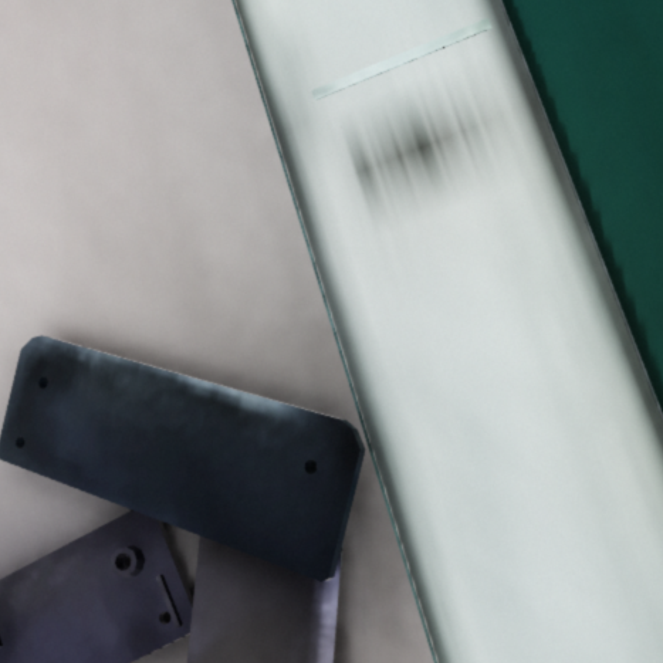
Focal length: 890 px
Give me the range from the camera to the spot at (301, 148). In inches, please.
6.8 inches
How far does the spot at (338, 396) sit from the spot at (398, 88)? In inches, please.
2.4 inches
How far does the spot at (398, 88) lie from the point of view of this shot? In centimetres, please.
17.1 centimetres
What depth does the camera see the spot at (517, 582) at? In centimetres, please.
14.4 centimetres
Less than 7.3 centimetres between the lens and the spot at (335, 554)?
Nope
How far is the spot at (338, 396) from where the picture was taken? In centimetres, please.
18.2 centimetres
